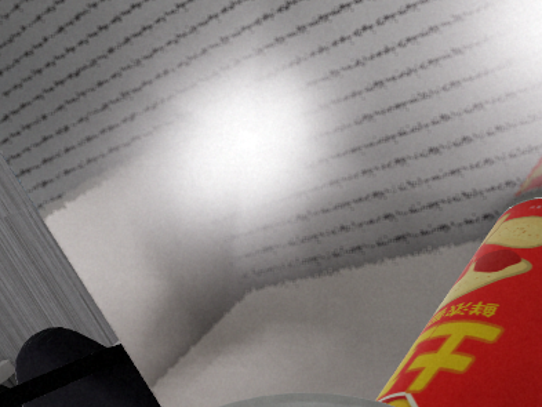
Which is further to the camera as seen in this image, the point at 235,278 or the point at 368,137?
the point at 235,278

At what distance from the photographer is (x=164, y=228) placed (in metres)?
0.51

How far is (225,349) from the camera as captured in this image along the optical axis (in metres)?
0.54

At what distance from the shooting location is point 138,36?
439mm

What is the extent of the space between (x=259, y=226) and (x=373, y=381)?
11.7 centimetres

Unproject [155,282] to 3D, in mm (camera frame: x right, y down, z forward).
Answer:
(-81, 55, 546)

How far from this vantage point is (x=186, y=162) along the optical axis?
46.7cm

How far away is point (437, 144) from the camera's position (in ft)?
1.18

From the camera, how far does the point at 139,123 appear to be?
47.4 cm

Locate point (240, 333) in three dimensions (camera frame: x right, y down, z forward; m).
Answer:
(-0.020, 0.087, 0.518)

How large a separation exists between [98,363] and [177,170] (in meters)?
1.00

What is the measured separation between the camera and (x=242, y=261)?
0.48m

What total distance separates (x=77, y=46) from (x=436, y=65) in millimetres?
237

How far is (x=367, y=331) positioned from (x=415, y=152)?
0.13 metres

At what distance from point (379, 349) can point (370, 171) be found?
4.69 inches

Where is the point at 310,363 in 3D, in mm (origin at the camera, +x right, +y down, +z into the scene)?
(26, 102, 492)

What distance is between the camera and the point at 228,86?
418 millimetres

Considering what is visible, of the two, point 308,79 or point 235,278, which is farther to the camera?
point 235,278

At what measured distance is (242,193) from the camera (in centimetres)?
45.3

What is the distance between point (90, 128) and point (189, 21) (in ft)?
0.42
